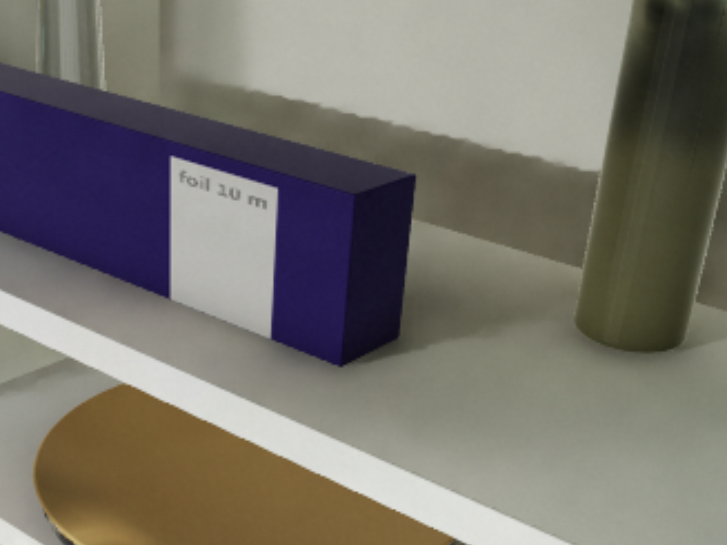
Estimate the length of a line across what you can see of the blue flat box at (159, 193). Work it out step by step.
Physical size ≈ 8.6 cm
Endpoints: (135, 284), (182, 111)
Apparent size = √((182 − 135)² + (284 − 111)²) = 179 px
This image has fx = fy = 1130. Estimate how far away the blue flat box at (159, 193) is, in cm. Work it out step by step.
Depth = focal length × physical size / apparent size = 1130 × 8.6 / 179 = 54.3 cm
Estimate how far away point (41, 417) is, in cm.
70.7
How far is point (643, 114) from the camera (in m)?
0.468
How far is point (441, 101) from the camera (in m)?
0.628
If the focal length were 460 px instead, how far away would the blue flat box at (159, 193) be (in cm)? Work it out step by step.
Depth = focal length × physical size / apparent size = 460 × 8.6 / 179 = 22.1 cm
